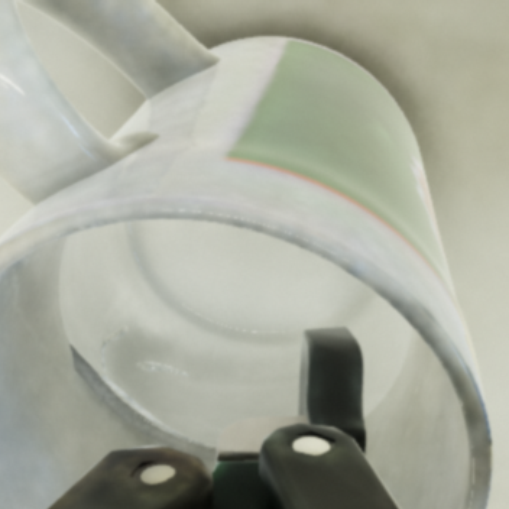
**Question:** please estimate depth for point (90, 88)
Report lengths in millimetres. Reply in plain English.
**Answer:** The depth is 251 millimetres.

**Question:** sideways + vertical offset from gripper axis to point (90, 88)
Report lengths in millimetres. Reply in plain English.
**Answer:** Move the gripper 74 millimetres to the left and 33 millimetres up.

